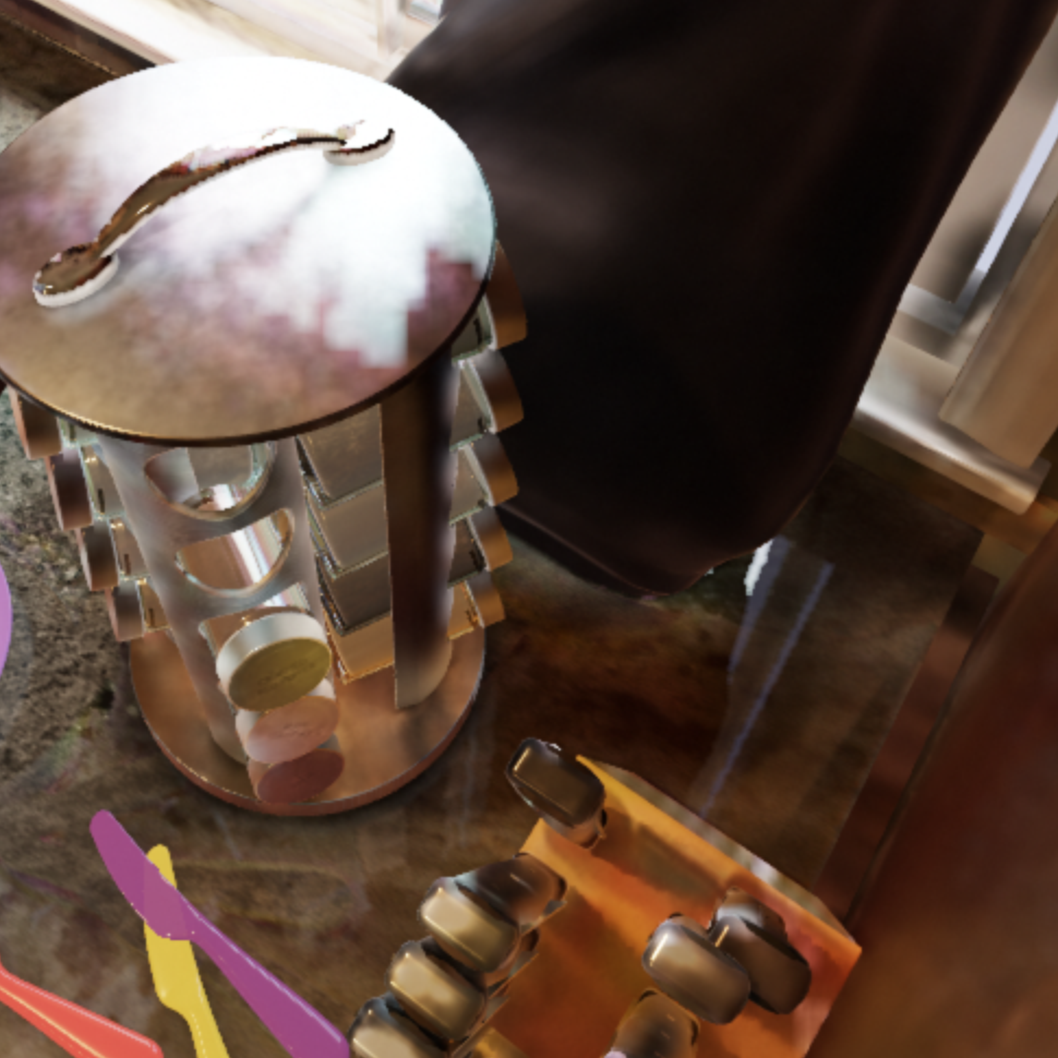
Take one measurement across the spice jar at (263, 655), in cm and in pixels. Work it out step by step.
True span ≈ 4.3 cm
Endpoints: (218, 674), (322, 632)
Apparent span = √((322 - 218)² + (674 - 632)²) = 112 px
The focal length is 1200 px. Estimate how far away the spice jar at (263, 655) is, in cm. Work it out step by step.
Depth = focal length · true span / apparent span = 1200 · 4.3 / 112 = 46.1 cm
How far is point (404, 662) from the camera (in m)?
0.594
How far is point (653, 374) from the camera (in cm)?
60.0
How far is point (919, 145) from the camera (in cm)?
44.8
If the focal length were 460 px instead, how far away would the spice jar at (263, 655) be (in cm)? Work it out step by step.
Depth = focal length · true span / apparent span = 460 · 4.3 / 112 = 17.7 cm
